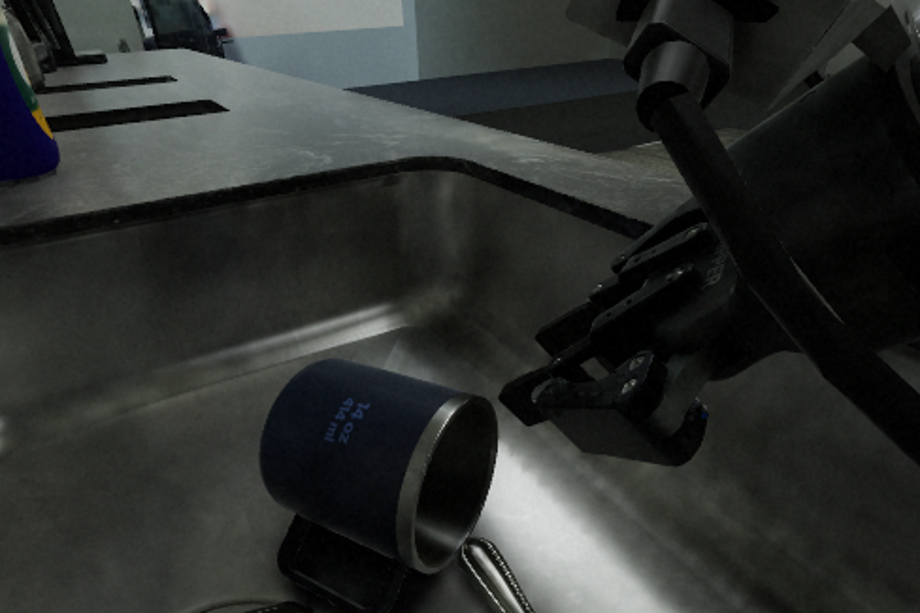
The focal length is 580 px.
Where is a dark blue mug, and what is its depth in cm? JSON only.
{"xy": [330, 423], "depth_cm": 27.9}
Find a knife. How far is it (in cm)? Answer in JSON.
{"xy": [492, 579], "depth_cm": 28.4}
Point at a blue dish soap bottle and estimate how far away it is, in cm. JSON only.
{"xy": [10, 114], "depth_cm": 42.6}
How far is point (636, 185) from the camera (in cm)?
37.2
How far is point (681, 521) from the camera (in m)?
0.310
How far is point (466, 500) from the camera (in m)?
0.328
